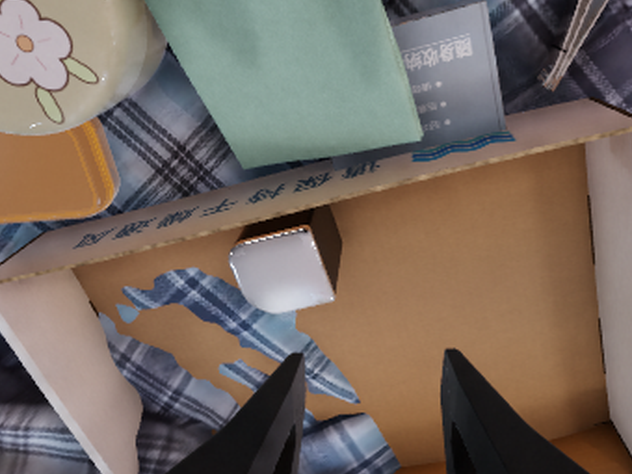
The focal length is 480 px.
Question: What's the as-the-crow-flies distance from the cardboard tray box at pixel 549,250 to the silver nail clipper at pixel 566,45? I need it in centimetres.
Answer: 9.0 centimetres

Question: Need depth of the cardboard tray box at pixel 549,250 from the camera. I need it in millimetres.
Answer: 206 millimetres

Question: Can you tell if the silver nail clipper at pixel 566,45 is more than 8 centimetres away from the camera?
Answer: Yes

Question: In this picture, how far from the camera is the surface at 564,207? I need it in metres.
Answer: 0.194 metres

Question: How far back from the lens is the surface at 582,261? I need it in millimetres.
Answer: 207 millimetres

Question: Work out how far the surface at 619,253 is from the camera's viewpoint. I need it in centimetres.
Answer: 17.8 centimetres

